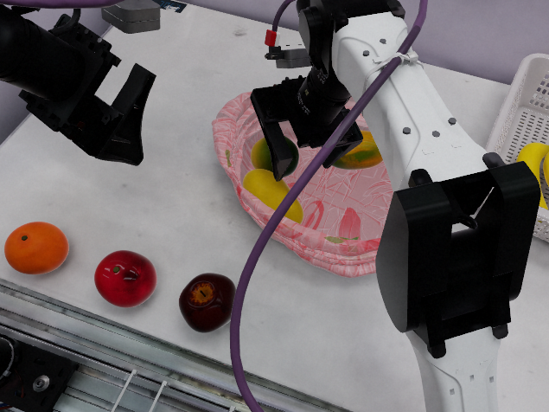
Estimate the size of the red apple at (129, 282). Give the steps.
Physical size ≈ 8.2 cm
Edges: (104, 257), (146, 299)
Size in the image = √((146 − 104)² + (299 − 257)²) = 59 px
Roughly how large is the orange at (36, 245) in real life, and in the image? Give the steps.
Physical size ≈ 7.6 cm
Edges: (36, 221), (36, 274)
Size in the image = 274 − 221 = 53 px
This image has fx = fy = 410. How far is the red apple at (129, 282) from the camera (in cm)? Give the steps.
Depth = focal length × physical size ÷ size in the image = 410 × 8.2 ÷ 59 = 57.0 cm
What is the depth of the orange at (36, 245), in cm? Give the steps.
Depth = focal length × physical size ÷ size in the image = 410 × 7.6 ÷ 53 = 58.8 cm
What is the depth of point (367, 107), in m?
0.336
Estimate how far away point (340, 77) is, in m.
0.376
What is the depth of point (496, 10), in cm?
78.1
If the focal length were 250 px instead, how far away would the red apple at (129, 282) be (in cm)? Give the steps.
Depth = focal length × physical size ÷ size in the image = 250 × 8.2 ÷ 59 = 34.7 cm
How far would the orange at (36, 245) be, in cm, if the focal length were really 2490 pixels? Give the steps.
Depth = focal length × physical size ÷ size in the image = 2490 × 7.6 ÷ 53 = 357.1 cm
